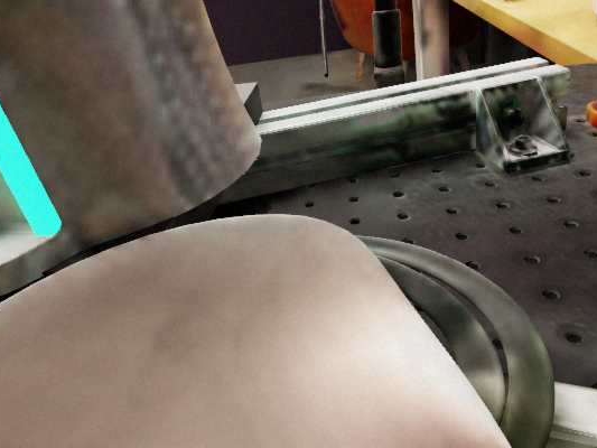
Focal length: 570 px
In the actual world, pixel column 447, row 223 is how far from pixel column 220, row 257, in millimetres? Approximately 185 mm.
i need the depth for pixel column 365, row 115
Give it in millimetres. Approximately 330 mm.
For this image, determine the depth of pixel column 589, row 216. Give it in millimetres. Approximately 268 mm.
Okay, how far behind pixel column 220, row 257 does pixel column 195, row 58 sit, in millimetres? Approximately 90 mm.
